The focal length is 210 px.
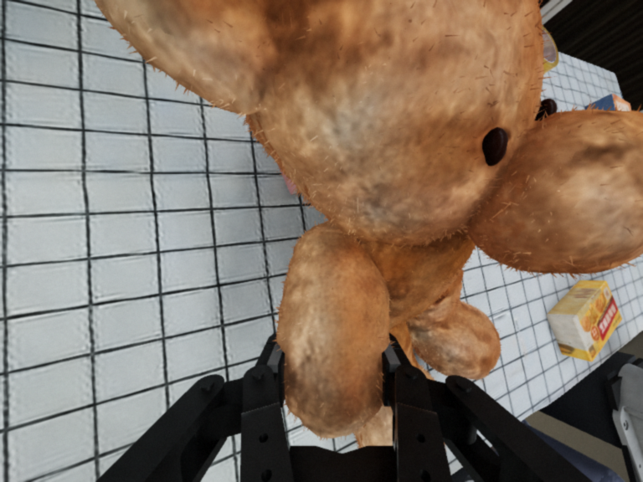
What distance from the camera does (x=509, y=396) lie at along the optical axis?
1.061ft

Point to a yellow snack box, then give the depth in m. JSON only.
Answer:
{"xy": [592, 306], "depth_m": 0.372}

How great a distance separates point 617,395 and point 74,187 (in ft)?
2.910

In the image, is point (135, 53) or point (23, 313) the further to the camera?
point (135, 53)

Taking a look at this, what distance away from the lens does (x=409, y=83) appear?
2.37 inches

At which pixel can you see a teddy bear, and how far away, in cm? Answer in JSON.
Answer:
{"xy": [362, 88], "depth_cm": 6.2}

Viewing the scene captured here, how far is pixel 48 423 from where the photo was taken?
6.23 inches

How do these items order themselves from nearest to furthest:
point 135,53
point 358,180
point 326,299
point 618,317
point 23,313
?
point 358,180 → point 326,299 → point 23,313 → point 135,53 → point 618,317

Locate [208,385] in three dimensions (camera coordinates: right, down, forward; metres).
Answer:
(-0.043, 0.055, 0.082)

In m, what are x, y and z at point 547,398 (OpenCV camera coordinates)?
(0.374, 0.260, 0.353)

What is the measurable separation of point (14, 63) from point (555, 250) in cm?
38.6

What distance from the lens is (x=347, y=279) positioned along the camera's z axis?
0.360 feet

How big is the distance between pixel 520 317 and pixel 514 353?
6.0 centimetres

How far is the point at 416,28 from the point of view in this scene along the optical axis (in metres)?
0.055

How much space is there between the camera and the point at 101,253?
0.182 m

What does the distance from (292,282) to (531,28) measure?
13.1 cm

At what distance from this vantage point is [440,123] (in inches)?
2.65

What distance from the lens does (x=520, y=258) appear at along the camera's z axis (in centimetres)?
8.1

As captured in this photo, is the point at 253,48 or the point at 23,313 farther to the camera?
the point at 23,313
